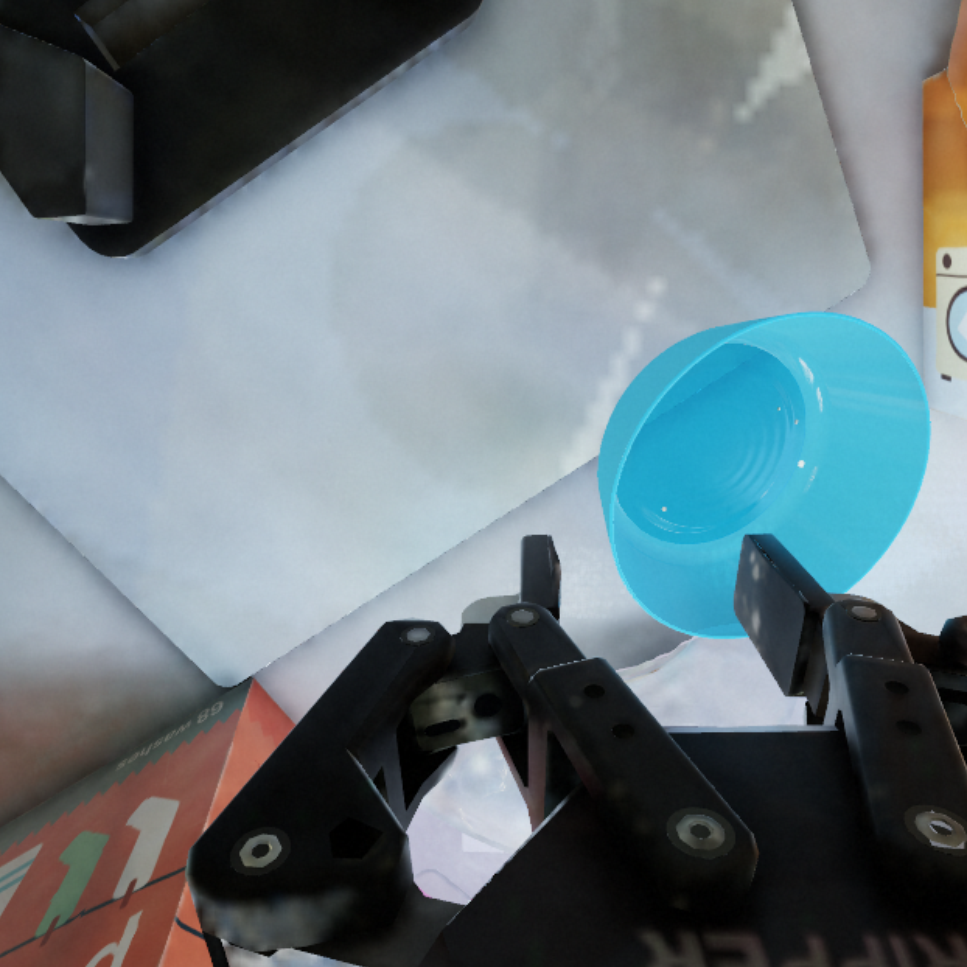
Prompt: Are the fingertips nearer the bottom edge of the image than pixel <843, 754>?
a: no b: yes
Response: a

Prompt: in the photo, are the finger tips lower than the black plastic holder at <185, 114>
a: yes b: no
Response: a

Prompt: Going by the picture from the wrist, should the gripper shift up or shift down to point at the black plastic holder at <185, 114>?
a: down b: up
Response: b

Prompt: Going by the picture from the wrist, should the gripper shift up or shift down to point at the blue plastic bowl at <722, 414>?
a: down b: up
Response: b

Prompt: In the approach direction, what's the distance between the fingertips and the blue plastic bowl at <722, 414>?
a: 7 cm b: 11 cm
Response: b

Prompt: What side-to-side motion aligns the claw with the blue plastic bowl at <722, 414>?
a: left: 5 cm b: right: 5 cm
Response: b

